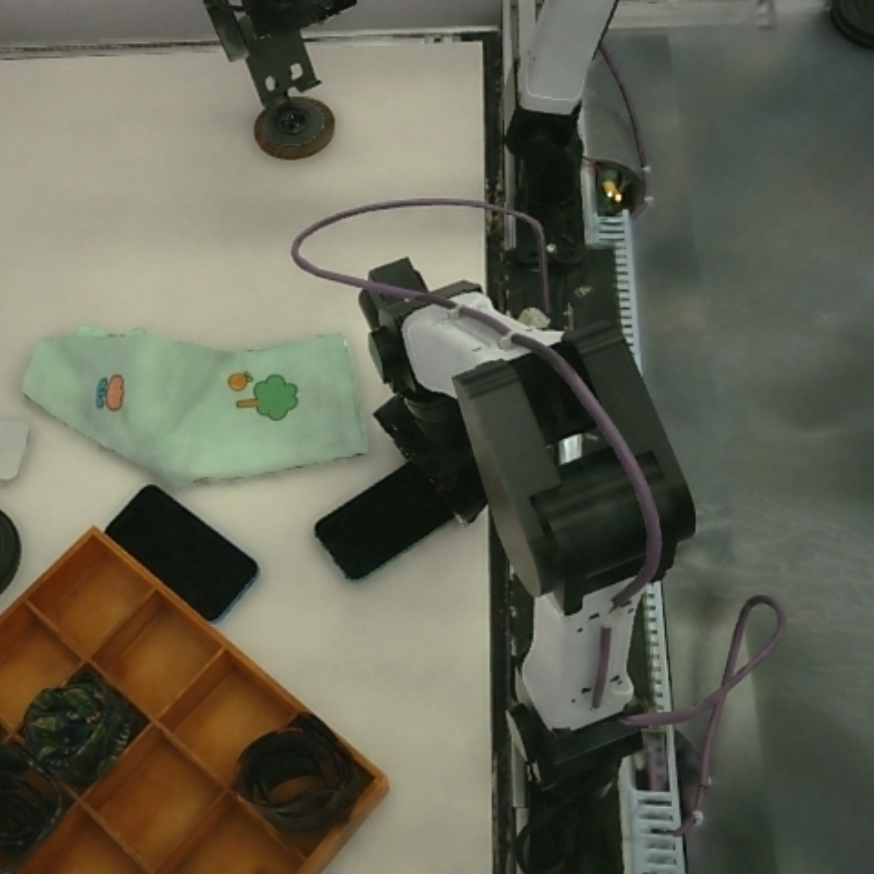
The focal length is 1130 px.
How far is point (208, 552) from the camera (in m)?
1.036
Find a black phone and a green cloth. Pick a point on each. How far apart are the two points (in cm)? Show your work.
Black phone: pixel (365, 545), depth ≈ 102.5 cm
Green cloth: pixel (283, 386), depth ≈ 112.1 cm
Gap in the image plane ≈ 16.7 cm
Depth gap = 112.1 − 102.5 = 9.6 cm
Total distance = √(gap in the image plane² + depth gap²) = √(16.7² + 9.6²) = 19.3 cm
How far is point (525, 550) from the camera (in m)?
0.590
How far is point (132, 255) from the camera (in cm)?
123.5
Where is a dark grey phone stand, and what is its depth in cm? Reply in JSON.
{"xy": [297, 135], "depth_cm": 128.2}
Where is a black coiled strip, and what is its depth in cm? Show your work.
Location: (286, 745)
Opposite edges: (254, 810), (342, 742)
Size in the image = √((342 − 254)² + (810 − 742)²) = 111 px
Actual size ≈ 8.5 cm
Distance from the camera = focal length × actual size ÷ size in the image = 1130 × 8.5 ÷ 111 = 86.5 cm
